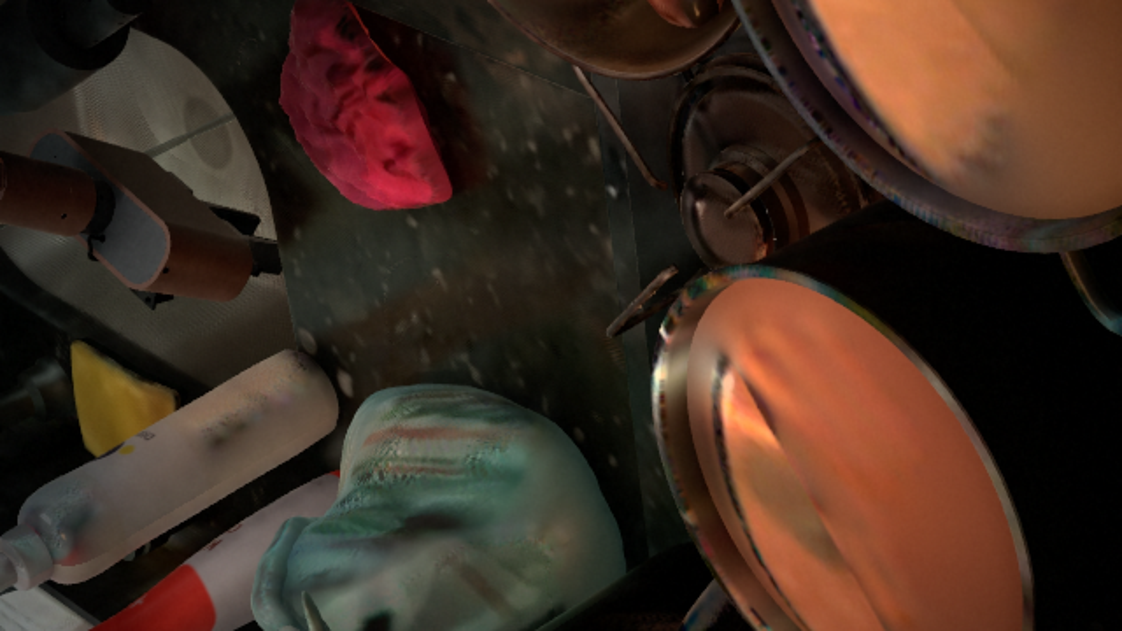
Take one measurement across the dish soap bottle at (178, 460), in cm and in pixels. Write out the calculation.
Actual size ≈ 6.0 cm
Opposite edges: (156, 422), (206, 506)
Size in pixels = √((206 − 156)² + (506 − 422)²) = 98 px
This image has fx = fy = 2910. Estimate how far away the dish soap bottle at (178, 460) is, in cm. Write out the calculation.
Distance from the camera = focal length × actual size ÷ size in pixels = 2910 × 6.0 ÷ 98 = 178.2 cm
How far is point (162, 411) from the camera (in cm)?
201.5
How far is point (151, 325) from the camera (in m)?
2.099
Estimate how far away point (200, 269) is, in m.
1.830
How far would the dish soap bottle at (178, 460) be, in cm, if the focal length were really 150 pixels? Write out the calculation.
Distance from the camera = focal length × actual size ÷ size in pixels = 150 × 6.0 ÷ 98 = 9.2 cm
